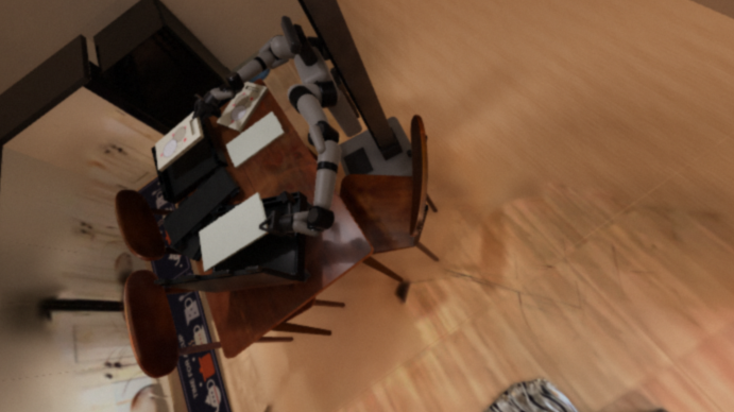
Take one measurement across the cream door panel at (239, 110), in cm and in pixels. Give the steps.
Actual size ≈ 27.6 cm
Endpoints: (228, 127), (257, 84)
Size in the image = √((257 - 228)² + (127 - 84)²) = 52 px
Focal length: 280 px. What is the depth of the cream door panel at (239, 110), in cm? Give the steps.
Depth = focal length × actual size / size in the image = 280 × 27.6 / 52 = 148.6 cm
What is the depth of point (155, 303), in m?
1.140
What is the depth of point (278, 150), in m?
1.290
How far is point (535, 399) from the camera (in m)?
1.329
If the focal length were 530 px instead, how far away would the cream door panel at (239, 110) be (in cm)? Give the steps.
Depth = focal length × actual size / size in the image = 530 × 27.6 / 52 = 281.3 cm
